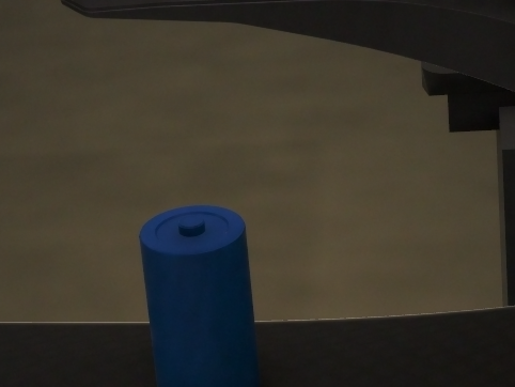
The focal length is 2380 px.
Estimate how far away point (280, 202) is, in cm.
252.2
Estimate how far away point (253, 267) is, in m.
2.400
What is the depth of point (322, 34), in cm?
59.3
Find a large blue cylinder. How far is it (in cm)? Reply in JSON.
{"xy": [223, 371], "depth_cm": 74.8}
